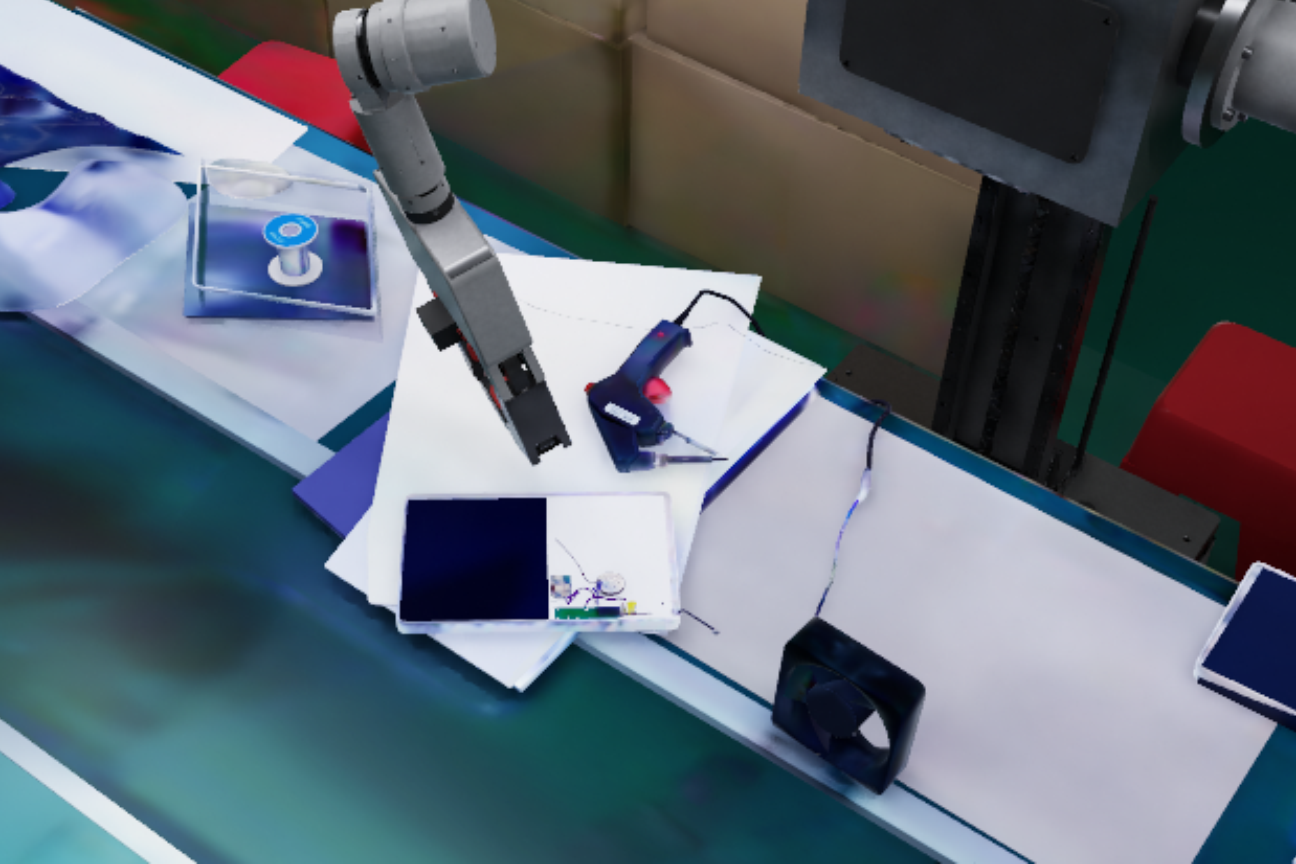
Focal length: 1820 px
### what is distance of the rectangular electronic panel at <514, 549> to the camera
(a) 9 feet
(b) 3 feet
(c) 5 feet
c

